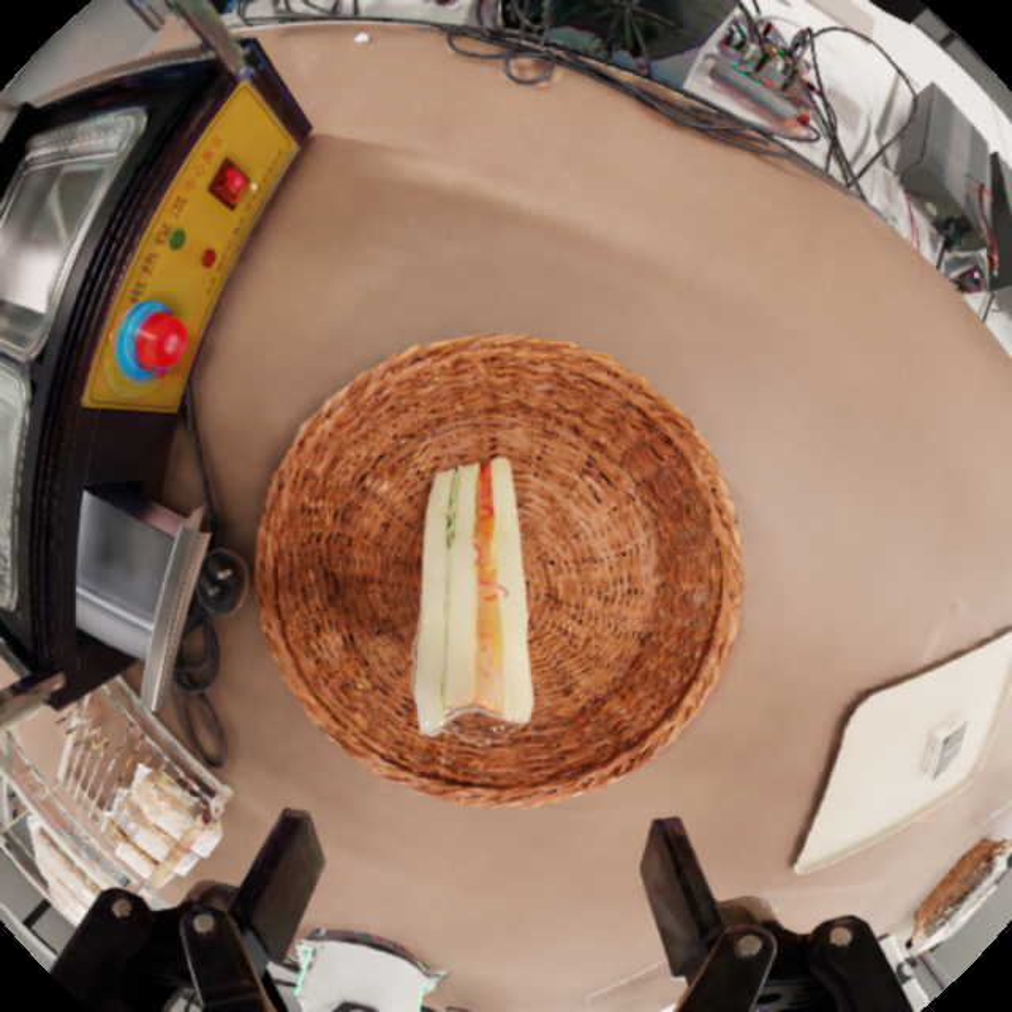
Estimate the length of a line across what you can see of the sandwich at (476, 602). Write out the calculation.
Real size ≈ 5.0 cm
Edge pixels: (420, 607), (526, 599)
Size in the image = √((526 - 420)² + (607 - 599)²) = 106 px
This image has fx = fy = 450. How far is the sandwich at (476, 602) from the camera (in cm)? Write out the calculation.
Depth = focal length × real size / size in the image = 450 × 5.0 / 106 = 21.2 cm
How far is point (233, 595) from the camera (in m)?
0.27
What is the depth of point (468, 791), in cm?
25.5
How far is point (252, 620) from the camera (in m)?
0.31
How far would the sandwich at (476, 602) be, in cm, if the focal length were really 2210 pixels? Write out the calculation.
Depth = focal length × real size / size in the image = 2210 × 5.0 / 106 = 104.2 cm
